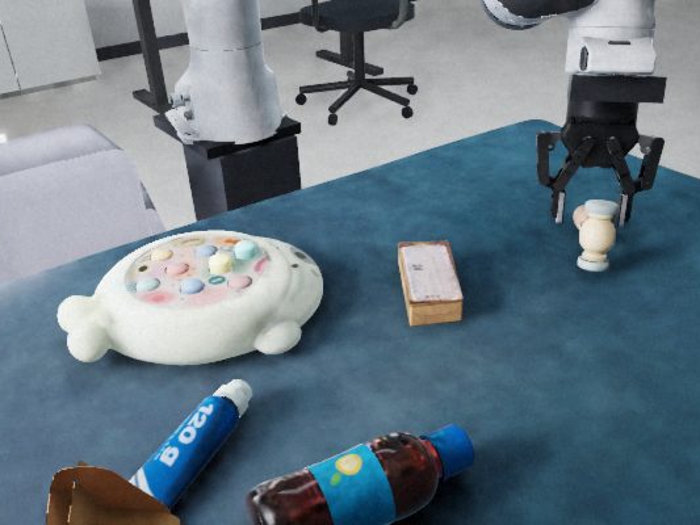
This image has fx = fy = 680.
[request] Depth check: which is nearer the camera, point (268, 82) or point (284, 284)?
Options: point (268, 82) | point (284, 284)
[reply] point (284, 284)
[request] Of the mallet near (596, 242) and point (11, 516), which has the smaller depth?
Options: the mallet near (596, 242) | point (11, 516)
[reply] point (11, 516)
[request] If I'm looking through this camera, how far away is point (616, 466)?
Options: 506 mm | 237 mm
[reply] 506 mm
[request] Range to point (121, 515)?
Options: 378 mm | 80 mm | 174 mm
[reply] 378 mm
